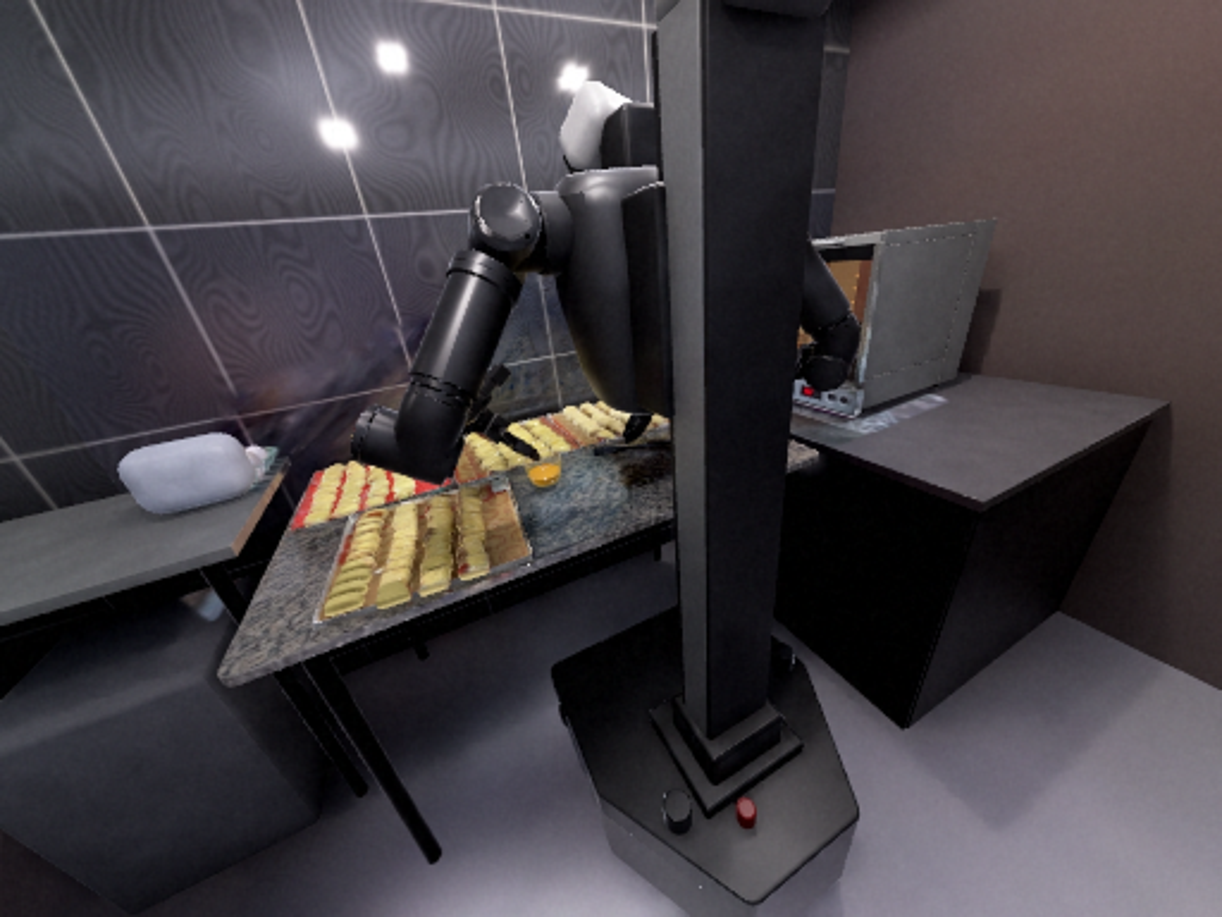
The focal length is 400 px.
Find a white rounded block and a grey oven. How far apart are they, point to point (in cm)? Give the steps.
White rounded block: at (182, 488), depth ~ 86.8 cm
Grey oven: at (932, 349), depth ~ 122.9 cm
Difference in the image plane ~ 194.7 cm
Depth difference = 122.9 - 86.8 = 36.1 cm
Distance = sqrt(difference in the image plane**2 + depth difference**2) = sqrt(194.7**2 + 36.1**2) = 198.0 cm
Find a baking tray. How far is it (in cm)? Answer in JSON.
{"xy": [492, 507], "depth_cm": 90.8}
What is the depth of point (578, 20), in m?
1.128
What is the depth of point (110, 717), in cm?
77.0
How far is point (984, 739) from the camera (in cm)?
107.8
